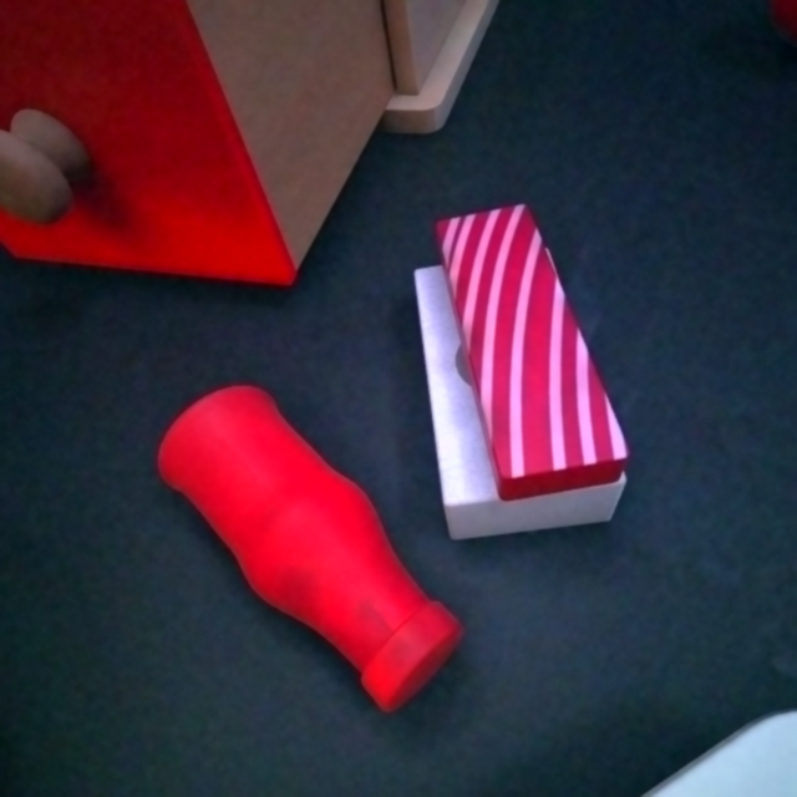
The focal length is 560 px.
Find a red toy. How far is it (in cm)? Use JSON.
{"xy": [294, 507], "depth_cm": 10.9}
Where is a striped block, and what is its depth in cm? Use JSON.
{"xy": [539, 343], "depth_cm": 11.7}
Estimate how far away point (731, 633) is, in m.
0.111
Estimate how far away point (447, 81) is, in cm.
22.8
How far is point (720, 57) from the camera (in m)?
0.227
